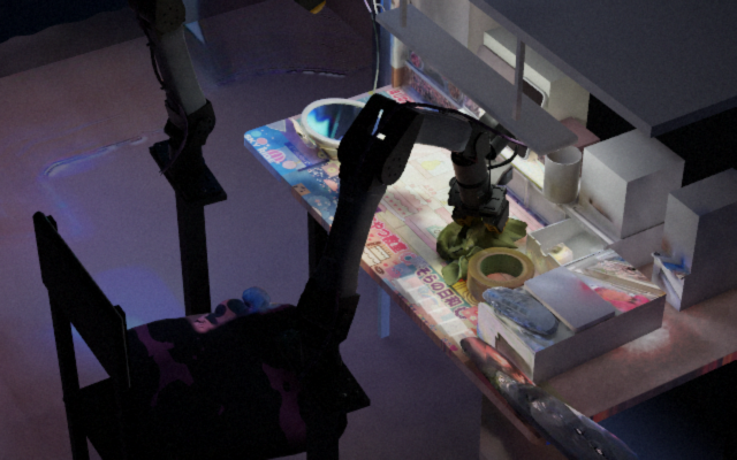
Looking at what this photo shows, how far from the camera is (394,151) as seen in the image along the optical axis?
253.8cm

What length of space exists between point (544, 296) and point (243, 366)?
647 mm

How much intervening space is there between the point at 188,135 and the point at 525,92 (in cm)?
63.6

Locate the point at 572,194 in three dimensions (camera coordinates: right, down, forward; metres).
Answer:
(0.363, -0.062, 2.936)

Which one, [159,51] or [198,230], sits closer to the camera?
[159,51]

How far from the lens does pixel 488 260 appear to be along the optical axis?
289.1 cm

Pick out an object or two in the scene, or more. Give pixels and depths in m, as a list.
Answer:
- white box [617,176]: 2.811 m
- small box [601,270]: 2.802 m
- chair [106,400]: 3.085 m

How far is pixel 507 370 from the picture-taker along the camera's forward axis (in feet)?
8.778

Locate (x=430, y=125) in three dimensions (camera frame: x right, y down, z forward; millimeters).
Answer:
(98, -166, 2629)

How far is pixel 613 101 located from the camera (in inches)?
95.13

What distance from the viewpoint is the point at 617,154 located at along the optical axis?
2.858 m

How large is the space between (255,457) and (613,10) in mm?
1003

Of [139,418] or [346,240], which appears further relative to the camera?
[139,418]

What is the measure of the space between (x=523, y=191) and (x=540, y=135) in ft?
1.235

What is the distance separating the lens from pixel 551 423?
258.1cm

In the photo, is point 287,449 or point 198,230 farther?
point 198,230

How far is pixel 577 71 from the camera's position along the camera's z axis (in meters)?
2.472

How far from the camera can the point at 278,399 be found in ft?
9.889
